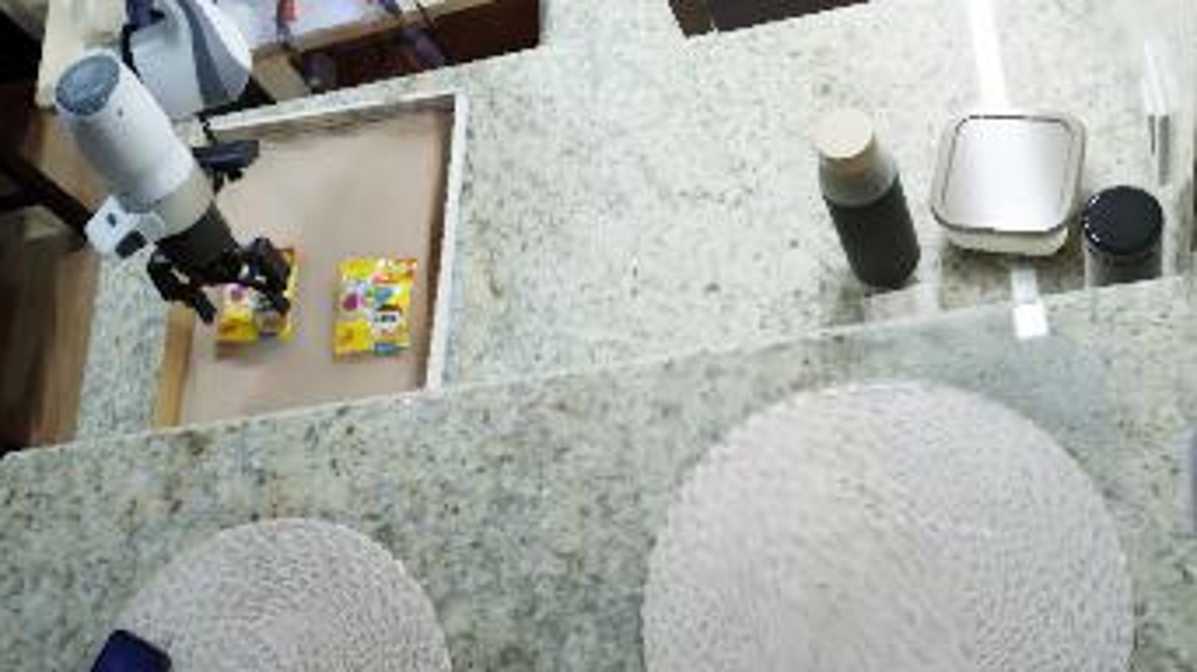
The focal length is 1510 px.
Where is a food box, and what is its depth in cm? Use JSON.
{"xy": [995, 208], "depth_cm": 139.5}
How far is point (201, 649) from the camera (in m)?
1.399
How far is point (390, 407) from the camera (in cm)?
145.2
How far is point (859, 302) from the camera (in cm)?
147.0
